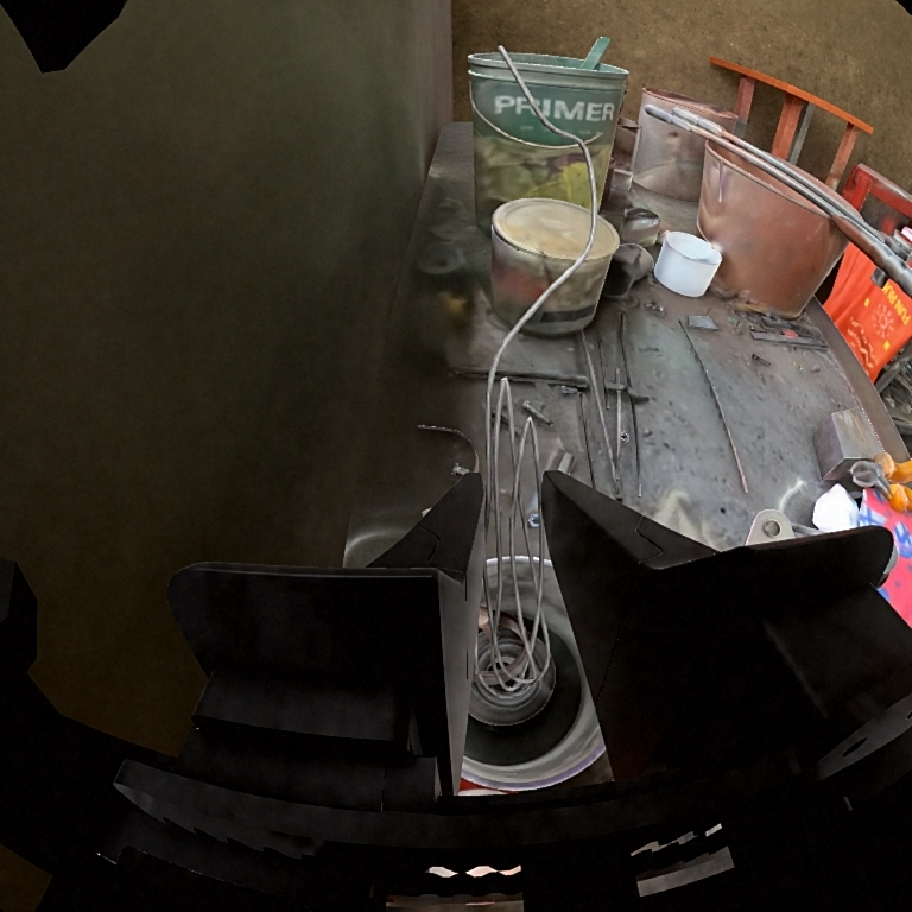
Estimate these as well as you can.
Query: Still short of the white plastic cup @ (676,265) after the jaws advance 900 millimeters straight ahead? True or false?
Result: false
Query: What's the left-right separation from the fingertips to the white plastic cup @ (676,265) in mm? Reply in plain English.
Result: With respect to the gripper tips, the lateral displacement of the white plastic cup @ (676,265) is 231 millimeters to the right.
Query: Does the orange handled pliers @ (888,469) lie closer than 700 millimeters to the tips of the claw? True or false?
Result: true
Query: How far is the white plastic cup @ (676,265) displaced vertically from the end effector's aim, in the end effector frame in mm? Reply in plain English.
Result: The vertical component of the white plastic cup @ (676,265)'s offset from the gripper axis, in the wrist image, is 74 millimeters up.
